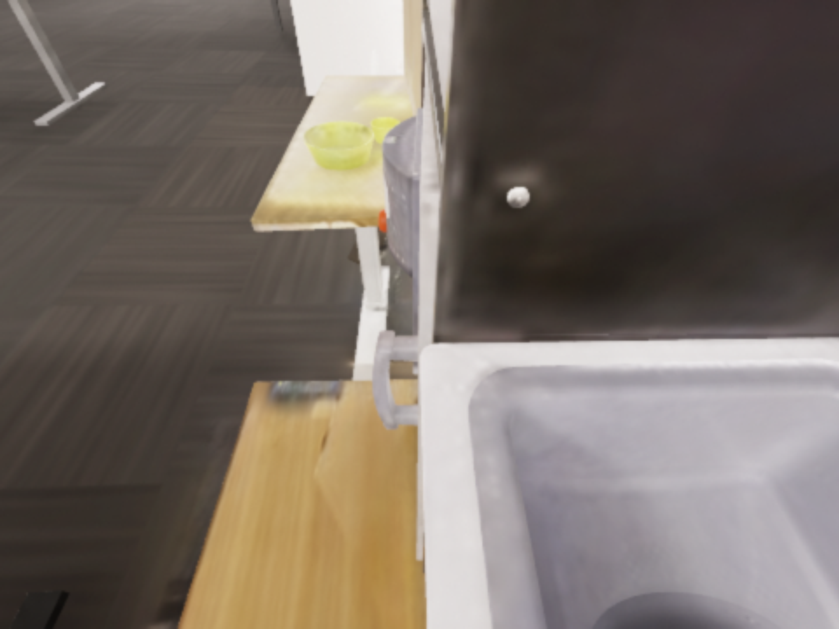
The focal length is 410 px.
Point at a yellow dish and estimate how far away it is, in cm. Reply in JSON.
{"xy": [338, 137], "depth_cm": 72.3}
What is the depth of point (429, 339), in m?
0.212
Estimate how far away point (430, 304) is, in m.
0.194
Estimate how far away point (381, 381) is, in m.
0.268
